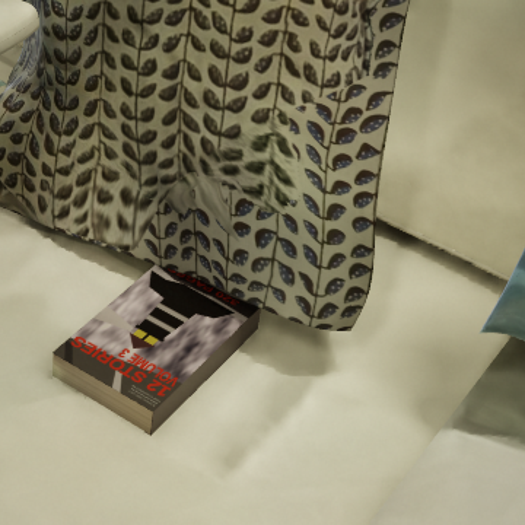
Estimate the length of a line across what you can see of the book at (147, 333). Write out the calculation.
Real size: about 10.9 cm
Edges: (113, 299), (201, 386)
Size in pixels = sqrt((201 - 113)^2 + (386 - 299)^2) = 124 px
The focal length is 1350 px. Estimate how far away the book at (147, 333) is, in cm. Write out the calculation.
Depth = focal length * real size / size in pixels = 1350 * 10.9 / 124 = 118.7 cm
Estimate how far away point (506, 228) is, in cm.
126.0
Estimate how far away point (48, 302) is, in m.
1.20
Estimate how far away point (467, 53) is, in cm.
125.2
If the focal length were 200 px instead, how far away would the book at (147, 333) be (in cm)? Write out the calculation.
Depth = focal length * real size / size in pixels = 200 * 10.9 / 124 = 17.6 cm
